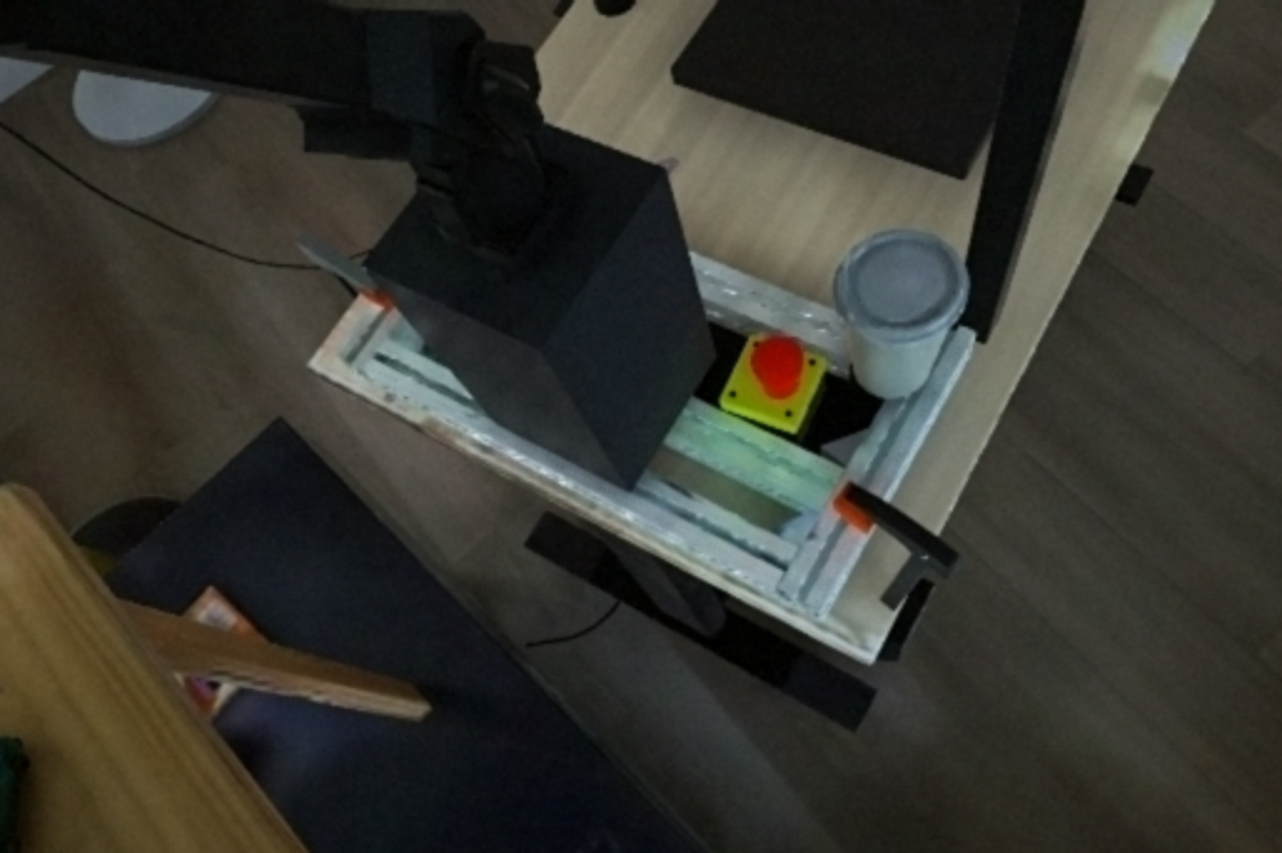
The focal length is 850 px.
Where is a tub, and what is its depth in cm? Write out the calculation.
Position in the image: (901, 308)
Edges: (855, 372), (929, 234)
Apparent size = sqrt((929 - 855)^2 + (372 - 234)^2) = 157 px
True size ≈ 11.5 cm
Distance from the camera = focal length * true size / apparent size = 850 * 11.5 / 157 = 62.3 cm
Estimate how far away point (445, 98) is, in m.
0.374
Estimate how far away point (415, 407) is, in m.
0.792
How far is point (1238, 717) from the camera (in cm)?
122.7
